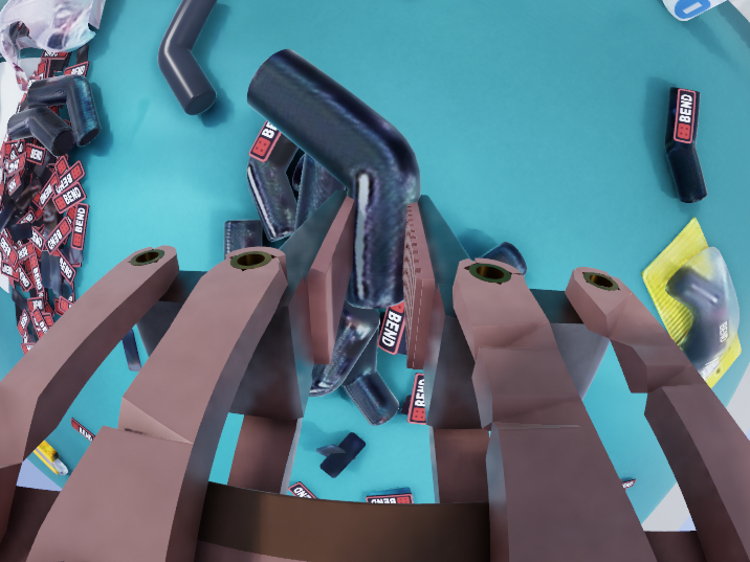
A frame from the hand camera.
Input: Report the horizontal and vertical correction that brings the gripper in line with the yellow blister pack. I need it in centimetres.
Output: Right 23.7 centimeters and down 6.7 centimeters
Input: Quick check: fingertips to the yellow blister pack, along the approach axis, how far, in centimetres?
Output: About 5.8 centimeters
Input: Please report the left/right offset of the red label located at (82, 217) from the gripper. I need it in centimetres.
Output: Left 22.8 centimeters
